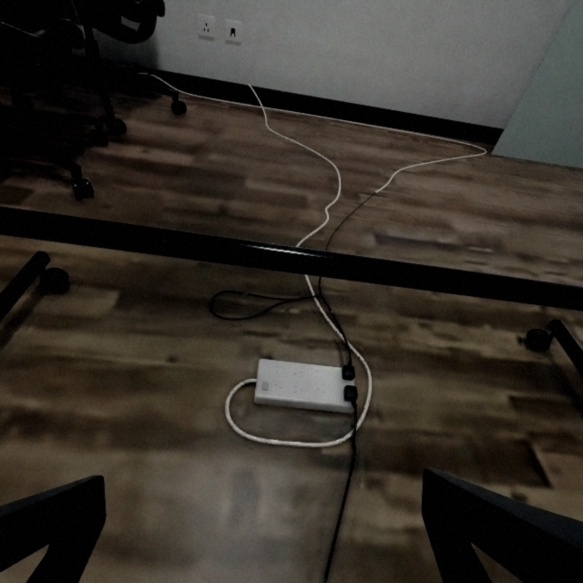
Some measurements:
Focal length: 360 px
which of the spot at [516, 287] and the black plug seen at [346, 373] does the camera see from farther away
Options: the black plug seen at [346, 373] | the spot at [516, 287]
the black plug seen at [346, 373]
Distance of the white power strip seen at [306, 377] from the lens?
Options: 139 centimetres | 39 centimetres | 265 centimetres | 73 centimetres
73 centimetres
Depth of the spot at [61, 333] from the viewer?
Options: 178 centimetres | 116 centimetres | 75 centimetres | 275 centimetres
75 centimetres
